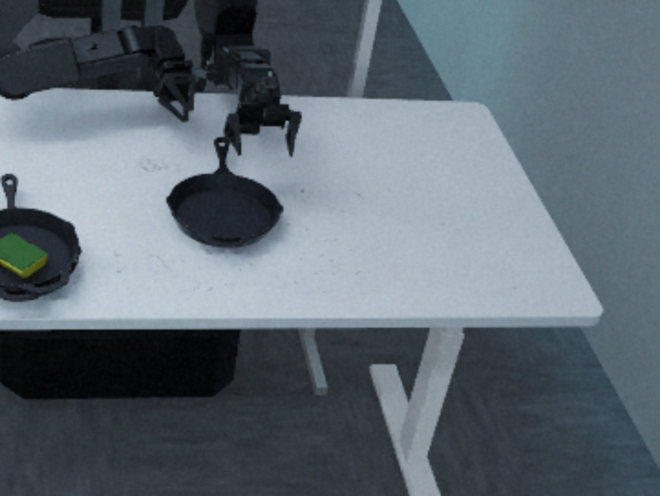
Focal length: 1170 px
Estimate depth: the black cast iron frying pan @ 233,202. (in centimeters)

236

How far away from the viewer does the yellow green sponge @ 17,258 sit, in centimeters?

205

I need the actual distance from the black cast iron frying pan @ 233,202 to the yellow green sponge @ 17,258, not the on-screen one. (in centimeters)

49

